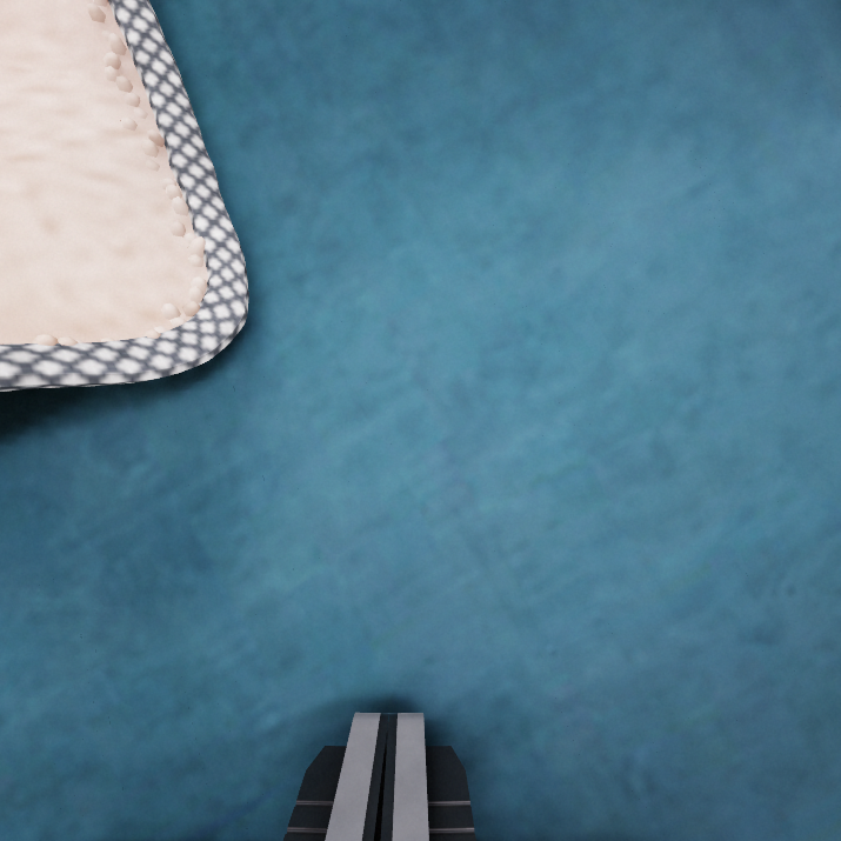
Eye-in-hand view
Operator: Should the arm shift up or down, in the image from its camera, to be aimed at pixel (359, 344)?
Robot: Up.
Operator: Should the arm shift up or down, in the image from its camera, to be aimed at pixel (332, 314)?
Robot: Up.
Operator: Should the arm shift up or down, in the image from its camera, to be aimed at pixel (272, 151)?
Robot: Up.
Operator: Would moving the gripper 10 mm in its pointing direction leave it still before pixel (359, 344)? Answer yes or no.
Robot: Yes.
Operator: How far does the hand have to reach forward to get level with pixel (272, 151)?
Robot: ~27 mm.
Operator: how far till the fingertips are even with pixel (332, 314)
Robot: ~22 mm.
